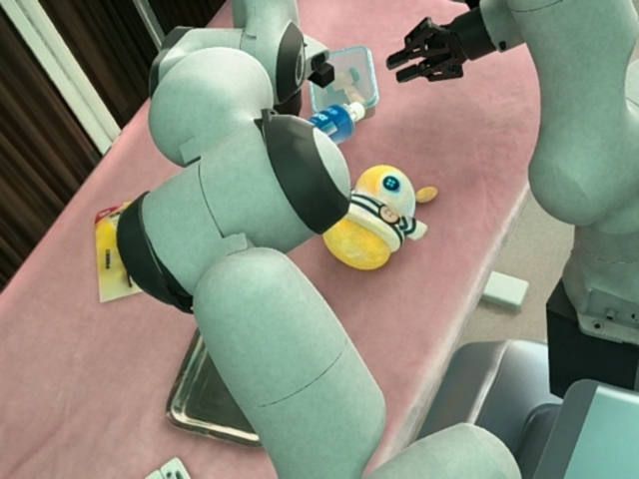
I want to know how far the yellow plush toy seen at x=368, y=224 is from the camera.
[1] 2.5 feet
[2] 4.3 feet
2
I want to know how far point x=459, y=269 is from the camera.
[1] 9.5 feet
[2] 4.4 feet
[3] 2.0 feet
2
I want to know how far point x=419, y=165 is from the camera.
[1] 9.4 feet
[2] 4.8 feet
2
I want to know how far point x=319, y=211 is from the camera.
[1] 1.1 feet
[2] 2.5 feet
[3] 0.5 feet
2
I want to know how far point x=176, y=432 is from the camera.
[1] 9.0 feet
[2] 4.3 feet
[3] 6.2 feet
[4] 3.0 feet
2
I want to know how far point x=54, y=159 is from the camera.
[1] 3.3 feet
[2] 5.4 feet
2
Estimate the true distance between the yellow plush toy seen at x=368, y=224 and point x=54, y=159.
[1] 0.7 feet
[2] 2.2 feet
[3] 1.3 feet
2
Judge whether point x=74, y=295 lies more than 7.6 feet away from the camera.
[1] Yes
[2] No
2
